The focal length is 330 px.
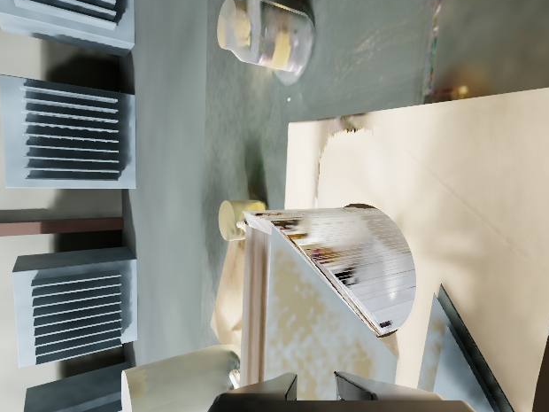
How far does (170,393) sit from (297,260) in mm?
1392

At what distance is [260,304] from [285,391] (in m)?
0.121

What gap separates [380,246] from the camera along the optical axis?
9.22 inches

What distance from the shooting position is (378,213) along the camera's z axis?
257mm

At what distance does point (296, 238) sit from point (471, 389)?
0.131 metres

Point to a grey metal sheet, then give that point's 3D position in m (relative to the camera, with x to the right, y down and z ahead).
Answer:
(426, 367), at (0.098, 0.104, 0.205)

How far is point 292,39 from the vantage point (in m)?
1.041

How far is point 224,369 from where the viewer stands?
1455 millimetres

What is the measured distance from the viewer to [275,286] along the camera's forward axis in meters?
0.200

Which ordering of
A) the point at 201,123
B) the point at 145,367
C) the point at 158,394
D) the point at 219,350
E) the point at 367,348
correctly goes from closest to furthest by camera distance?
the point at 367,348 → the point at 158,394 → the point at 145,367 → the point at 219,350 → the point at 201,123

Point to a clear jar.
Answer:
(280,46)

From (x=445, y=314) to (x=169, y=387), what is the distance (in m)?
1.420

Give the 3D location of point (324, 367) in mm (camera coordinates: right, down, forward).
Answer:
(34, 108, 217)

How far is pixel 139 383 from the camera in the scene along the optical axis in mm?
1329

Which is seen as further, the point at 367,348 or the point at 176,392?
the point at 176,392

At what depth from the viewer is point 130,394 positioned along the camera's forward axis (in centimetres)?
128.3

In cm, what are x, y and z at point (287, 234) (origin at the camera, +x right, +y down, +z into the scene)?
(0.8, 1.8, 20.2)

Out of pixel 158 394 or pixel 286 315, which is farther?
pixel 158 394

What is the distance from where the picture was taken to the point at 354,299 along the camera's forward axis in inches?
8.16
